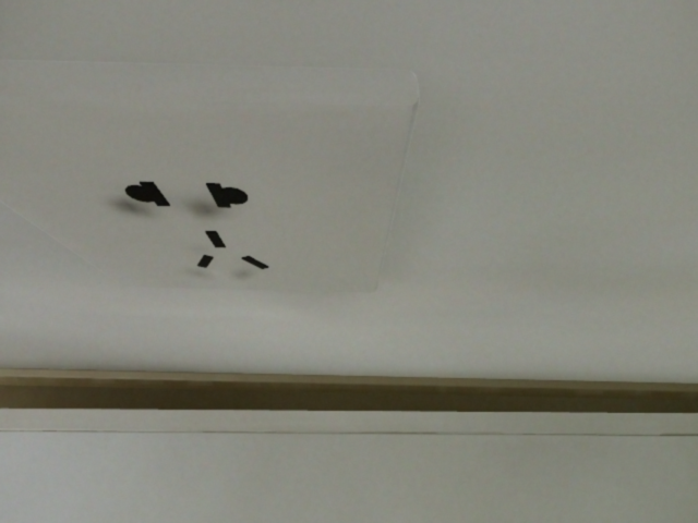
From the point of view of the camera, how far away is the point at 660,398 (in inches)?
16.52

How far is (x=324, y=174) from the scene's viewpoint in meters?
0.075

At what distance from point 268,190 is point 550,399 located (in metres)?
0.451

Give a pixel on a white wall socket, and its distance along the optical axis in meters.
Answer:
(125, 194), 0.083 meters

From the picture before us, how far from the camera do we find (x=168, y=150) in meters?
0.070

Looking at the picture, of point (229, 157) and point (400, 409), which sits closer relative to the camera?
point (229, 157)

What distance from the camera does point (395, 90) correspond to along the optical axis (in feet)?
0.195

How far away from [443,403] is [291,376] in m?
0.170

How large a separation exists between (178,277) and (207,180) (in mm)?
58

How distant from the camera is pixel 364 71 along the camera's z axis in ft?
0.199

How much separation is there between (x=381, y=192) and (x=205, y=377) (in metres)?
0.338

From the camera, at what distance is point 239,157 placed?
0.071 meters

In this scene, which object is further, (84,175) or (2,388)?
(2,388)

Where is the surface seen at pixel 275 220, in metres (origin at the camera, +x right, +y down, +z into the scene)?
(-0.017, -0.009, 0.091)

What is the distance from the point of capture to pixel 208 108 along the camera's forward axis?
0.198 feet

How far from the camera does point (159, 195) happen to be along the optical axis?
0.269 feet

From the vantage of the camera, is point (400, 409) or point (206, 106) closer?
point (206, 106)

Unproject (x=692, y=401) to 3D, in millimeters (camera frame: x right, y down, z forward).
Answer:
(366, 149, 434)
